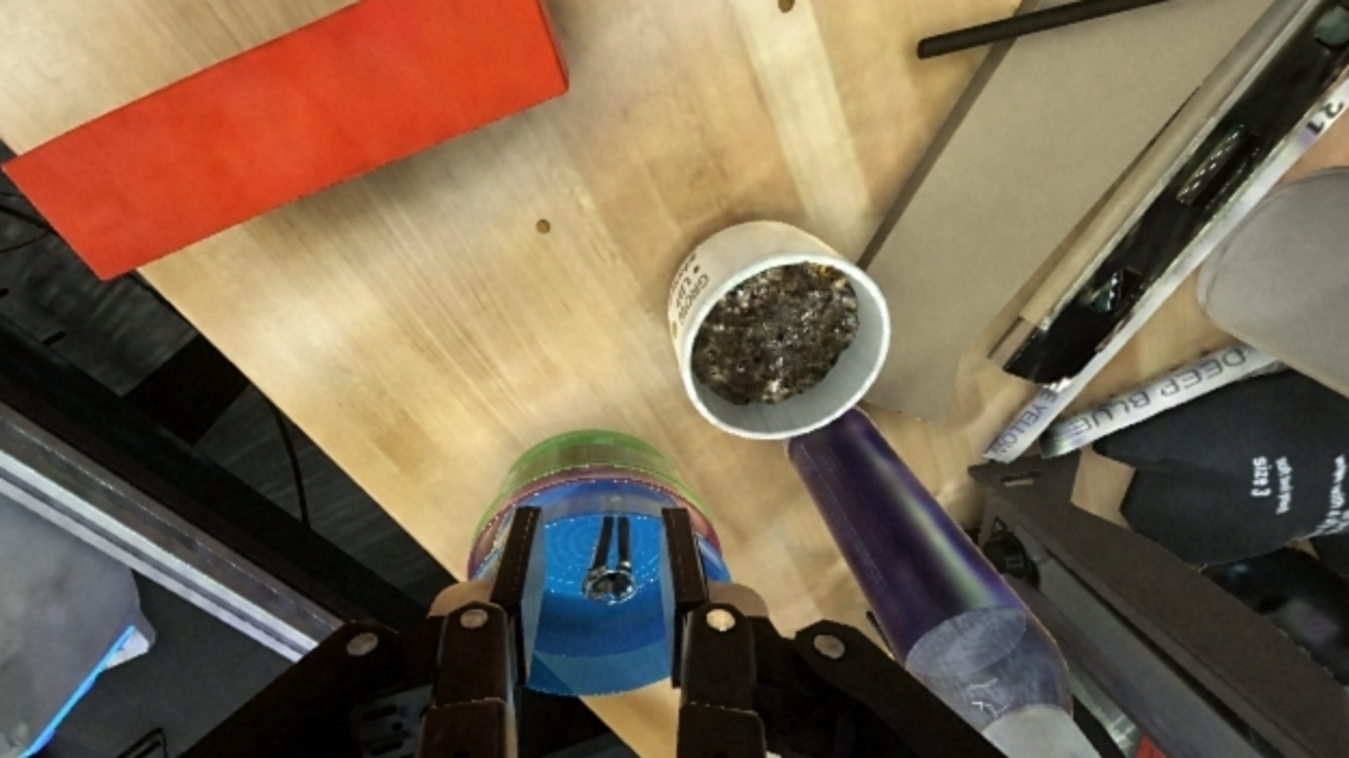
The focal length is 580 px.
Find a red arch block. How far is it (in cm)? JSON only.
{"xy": [130, 212], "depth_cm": 16.3}
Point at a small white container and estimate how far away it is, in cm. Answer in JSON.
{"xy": [720, 274], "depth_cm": 21.4}
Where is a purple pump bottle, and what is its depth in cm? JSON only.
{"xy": [955, 640], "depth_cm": 18.7}
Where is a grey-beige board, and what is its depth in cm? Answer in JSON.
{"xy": [1082, 82], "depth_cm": 22.1}
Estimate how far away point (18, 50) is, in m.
0.204
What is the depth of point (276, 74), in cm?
14.8
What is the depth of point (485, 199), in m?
0.241
